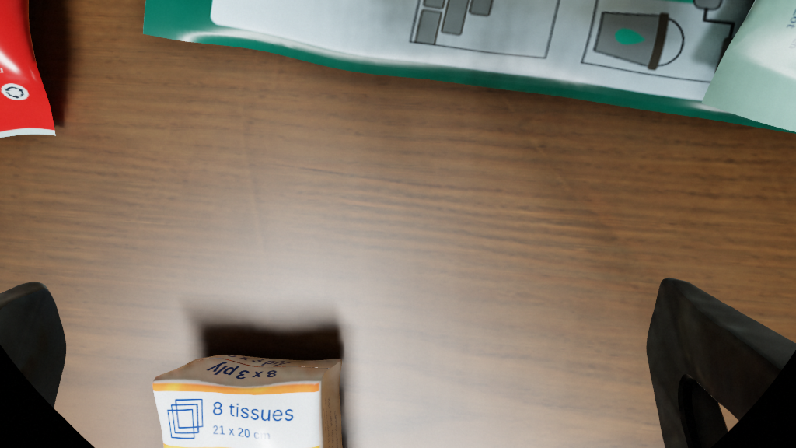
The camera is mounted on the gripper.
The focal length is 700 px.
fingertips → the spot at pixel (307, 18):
0.121 meters
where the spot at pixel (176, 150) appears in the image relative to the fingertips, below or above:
above
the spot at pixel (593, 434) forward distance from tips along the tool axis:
0.065 meters
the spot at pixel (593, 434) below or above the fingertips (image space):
below
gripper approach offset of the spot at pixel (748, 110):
0.080 meters
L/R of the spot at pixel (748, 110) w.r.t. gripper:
right
